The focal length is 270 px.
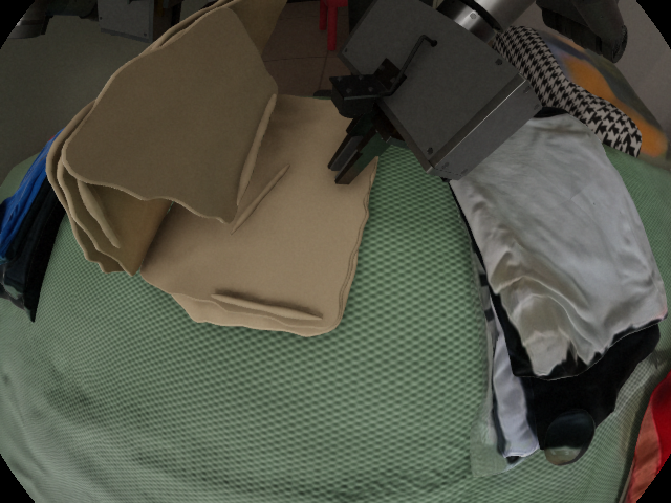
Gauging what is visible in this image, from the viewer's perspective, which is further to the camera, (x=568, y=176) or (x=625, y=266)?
(x=568, y=176)

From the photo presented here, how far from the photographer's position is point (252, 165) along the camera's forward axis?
17.9 cm

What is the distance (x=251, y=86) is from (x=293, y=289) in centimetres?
16.0

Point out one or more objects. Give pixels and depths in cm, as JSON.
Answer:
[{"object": "folded white shorts", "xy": [556, 227], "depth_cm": 17.3}, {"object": "red plastic stool", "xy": [330, 29], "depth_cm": 95.0}]

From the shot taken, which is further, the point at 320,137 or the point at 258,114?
the point at 320,137

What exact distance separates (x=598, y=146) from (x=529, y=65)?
1.373 feet

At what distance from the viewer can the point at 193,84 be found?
11.1 cm

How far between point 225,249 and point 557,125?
414 mm

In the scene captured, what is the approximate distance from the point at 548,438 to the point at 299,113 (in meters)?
0.396

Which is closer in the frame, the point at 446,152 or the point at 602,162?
the point at 446,152

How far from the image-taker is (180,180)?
0.407 feet

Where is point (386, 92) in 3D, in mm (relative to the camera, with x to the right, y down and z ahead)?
(34, -105, 155)

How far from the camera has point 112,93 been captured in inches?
2.73

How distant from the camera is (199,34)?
0.324 feet

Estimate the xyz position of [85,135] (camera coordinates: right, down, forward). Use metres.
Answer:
(-0.095, -0.044, 0.064)

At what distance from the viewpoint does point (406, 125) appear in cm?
15.6

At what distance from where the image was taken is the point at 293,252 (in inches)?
9.10

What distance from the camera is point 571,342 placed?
0.119 m
